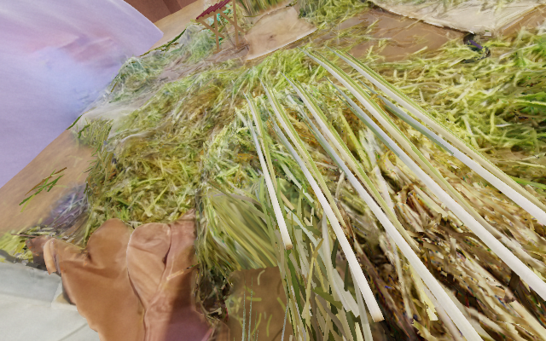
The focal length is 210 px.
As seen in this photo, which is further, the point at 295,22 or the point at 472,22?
the point at 295,22

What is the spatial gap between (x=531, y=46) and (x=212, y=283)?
1022mm

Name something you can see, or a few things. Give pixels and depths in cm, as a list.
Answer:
- flat tan slab (287, 26): 136.0 cm

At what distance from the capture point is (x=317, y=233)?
8.17 inches

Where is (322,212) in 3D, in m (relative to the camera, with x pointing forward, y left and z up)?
(0.239, -0.056, -0.048)

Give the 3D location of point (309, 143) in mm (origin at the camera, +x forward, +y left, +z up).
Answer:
(296, -51, 38)

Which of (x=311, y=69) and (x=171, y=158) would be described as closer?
(x=171, y=158)

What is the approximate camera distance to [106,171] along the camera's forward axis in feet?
2.514

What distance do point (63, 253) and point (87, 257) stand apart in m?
0.104

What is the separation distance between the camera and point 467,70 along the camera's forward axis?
0.605 meters

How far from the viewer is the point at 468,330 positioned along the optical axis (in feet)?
0.400

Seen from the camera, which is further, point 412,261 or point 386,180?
point 386,180

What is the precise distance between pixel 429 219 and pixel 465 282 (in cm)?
4.9

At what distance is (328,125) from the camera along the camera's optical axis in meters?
0.271

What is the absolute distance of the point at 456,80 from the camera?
604 millimetres

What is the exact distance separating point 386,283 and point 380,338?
4.1 cm

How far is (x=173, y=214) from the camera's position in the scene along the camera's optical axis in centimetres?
64.8

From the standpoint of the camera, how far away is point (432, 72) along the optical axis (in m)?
0.648
